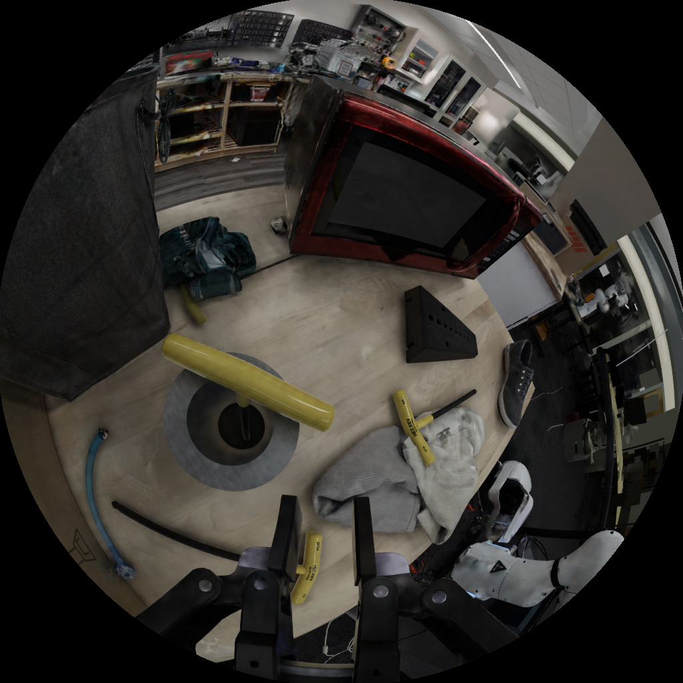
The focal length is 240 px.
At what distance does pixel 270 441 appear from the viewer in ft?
0.49

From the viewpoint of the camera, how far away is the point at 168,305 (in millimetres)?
293

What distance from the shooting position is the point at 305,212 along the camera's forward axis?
0.29 m

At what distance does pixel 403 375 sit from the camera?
39.4cm

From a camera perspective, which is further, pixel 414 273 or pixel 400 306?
pixel 414 273

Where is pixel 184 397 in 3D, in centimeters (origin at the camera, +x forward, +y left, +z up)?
(13.9, 11.0, -4.0)

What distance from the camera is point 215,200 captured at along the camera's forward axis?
39.3 centimetres

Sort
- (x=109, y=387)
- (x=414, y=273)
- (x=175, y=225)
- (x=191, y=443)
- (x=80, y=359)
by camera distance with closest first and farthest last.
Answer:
(x=191, y=443), (x=80, y=359), (x=109, y=387), (x=175, y=225), (x=414, y=273)

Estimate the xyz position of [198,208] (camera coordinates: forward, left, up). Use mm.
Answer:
(371, 292, 272)

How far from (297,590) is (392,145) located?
0.59 m

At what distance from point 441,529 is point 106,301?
542mm

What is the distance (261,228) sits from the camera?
0.40m

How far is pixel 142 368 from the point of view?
249mm

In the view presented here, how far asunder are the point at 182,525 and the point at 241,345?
0.27 metres

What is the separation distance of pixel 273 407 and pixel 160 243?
370 millimetres

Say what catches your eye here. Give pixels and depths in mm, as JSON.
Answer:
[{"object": "black wedge block", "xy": [453, 343], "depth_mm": 423}, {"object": "large hex key", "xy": [247, 383], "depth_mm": 131}]

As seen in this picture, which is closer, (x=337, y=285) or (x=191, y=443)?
(x=191, y=443)

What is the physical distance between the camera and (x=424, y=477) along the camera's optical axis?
0.30 m
